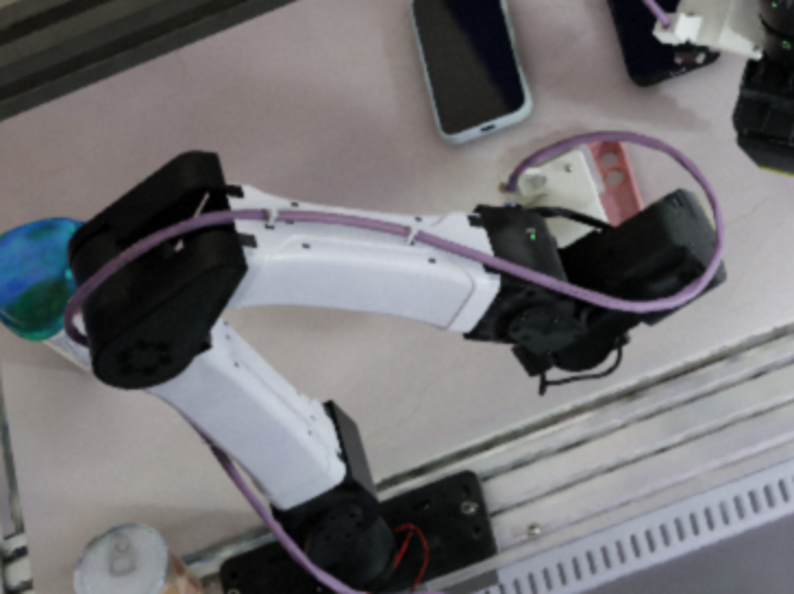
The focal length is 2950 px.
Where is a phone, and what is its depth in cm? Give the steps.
Pixel: (460, 20)
Opposite edges: (425, 63), (511, 41)
Span in the image = sqrt((511 - 425)^2 + (63 - 41)^2) = 89 px
True span ≈ 7.0 cm
Depth = focal length * true span / span in the image = 2950 * 7.0 / 89 = 232.0 cm
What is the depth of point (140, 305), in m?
1.746
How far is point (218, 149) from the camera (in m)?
2.346
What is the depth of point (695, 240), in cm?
190.8
